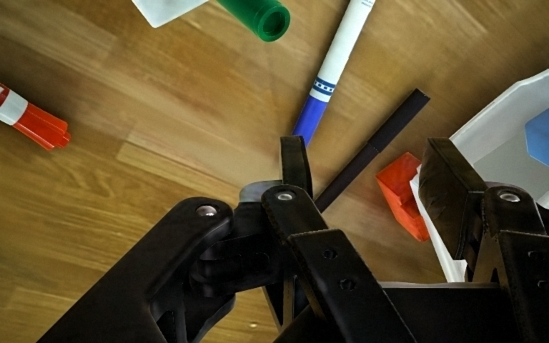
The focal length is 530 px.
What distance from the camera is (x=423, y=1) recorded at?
0.361 m

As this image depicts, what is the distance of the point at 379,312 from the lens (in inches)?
3.34

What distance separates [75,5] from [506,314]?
0.259 m

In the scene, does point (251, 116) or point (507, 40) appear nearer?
point (251, 116)

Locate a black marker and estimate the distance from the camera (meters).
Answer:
(344,178), 0.396 meters

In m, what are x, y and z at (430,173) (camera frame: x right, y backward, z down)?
(0.046, -0.156, 0.001)

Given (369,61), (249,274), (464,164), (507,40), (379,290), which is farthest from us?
(507,40)

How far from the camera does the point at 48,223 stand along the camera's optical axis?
329 mm

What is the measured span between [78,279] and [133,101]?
0.132 meters

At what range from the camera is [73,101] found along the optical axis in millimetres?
299

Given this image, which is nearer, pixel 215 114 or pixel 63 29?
pixel 63 29

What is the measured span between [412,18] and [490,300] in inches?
11.88

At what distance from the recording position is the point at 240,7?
0.563 ft

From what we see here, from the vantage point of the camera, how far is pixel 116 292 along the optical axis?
0.094m

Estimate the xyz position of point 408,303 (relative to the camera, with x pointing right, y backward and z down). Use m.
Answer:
(0.024, -0.096, 0.024)

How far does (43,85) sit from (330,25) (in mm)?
177

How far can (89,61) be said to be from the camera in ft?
0.959

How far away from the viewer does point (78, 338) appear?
0.085 metres
